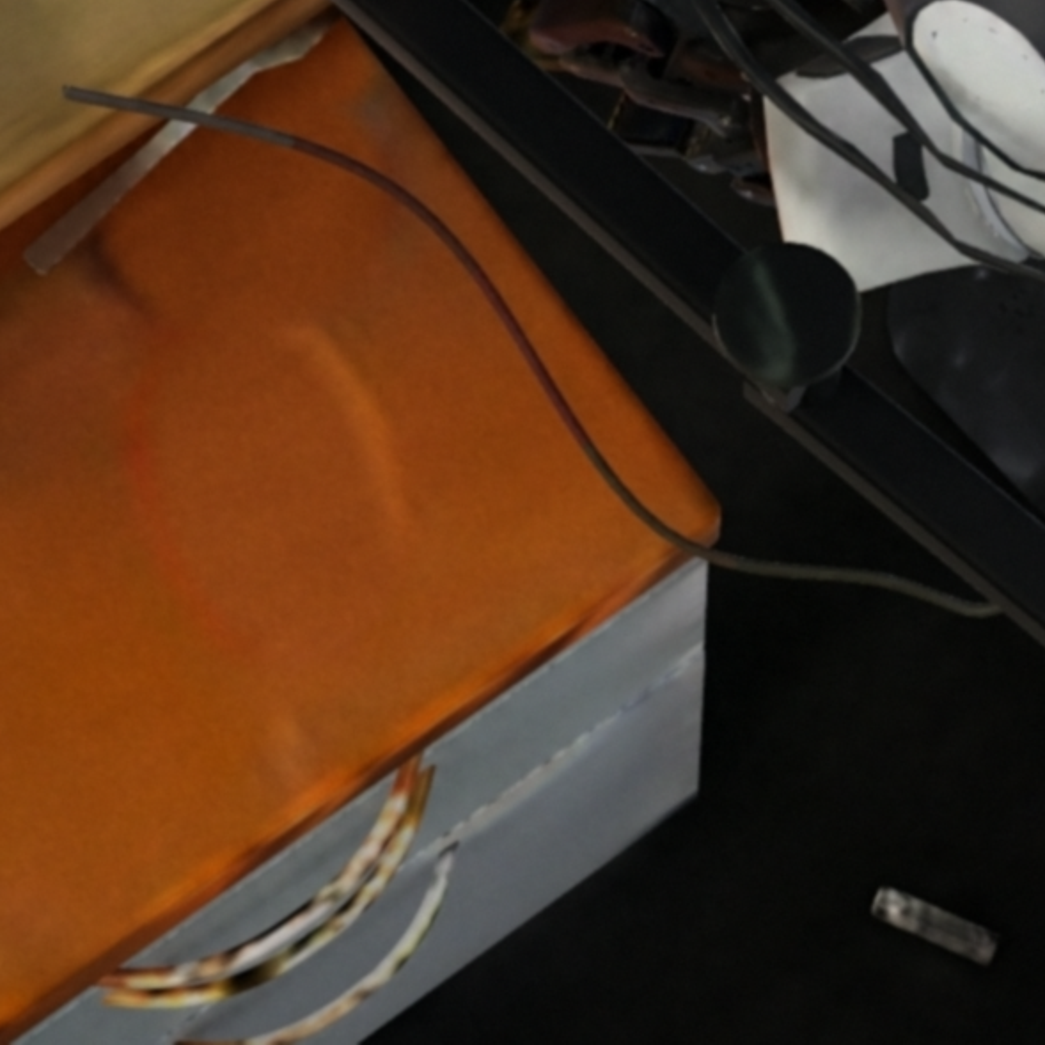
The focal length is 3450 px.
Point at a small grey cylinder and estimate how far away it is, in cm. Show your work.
Pixel: (971, 948)
Edge pixels: (876, 899), (993, 951)
Span in the image = √((993 − 876)² + (951 − 899)²) = 128 px
True span ≈ 6.0 cm
Distance from the camera = focal length × true span / span in the image = 3450 × 6.0 / 128 = 161.7 cm
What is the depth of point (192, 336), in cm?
117.4
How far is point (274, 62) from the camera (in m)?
1.20
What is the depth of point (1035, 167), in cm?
91.9
